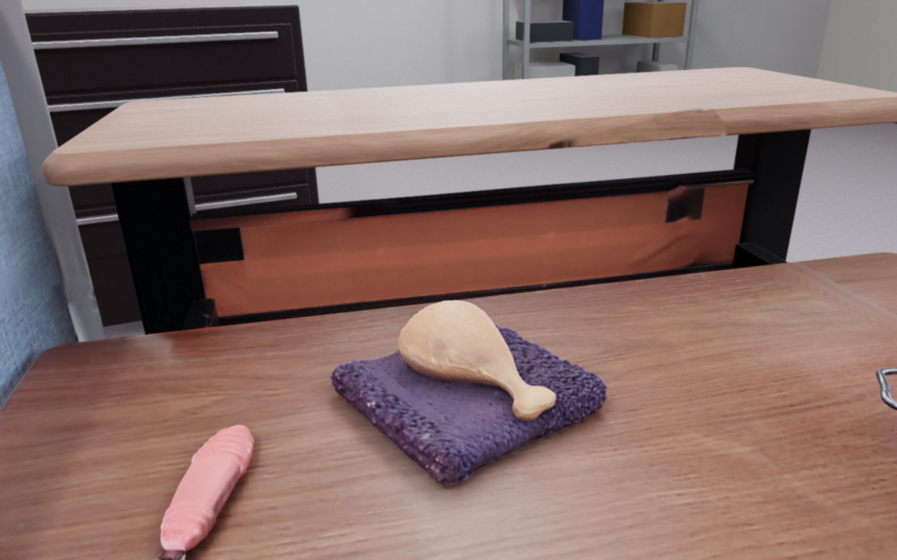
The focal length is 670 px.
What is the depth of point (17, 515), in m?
0.29
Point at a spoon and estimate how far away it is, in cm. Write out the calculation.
Pixel: (204, 489)
Edges: (181, 481), (222, 506)
Size in the image = sqrt((222 - 181)**2 + (506 - 481)**2) = 48 px
Real size ~ 2.1 cm
Distance from the camera = focal length * real size / size in the image = 670 * 2.1 / 48 = 29.3 cm
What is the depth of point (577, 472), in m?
0.30
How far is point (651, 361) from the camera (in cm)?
39.3
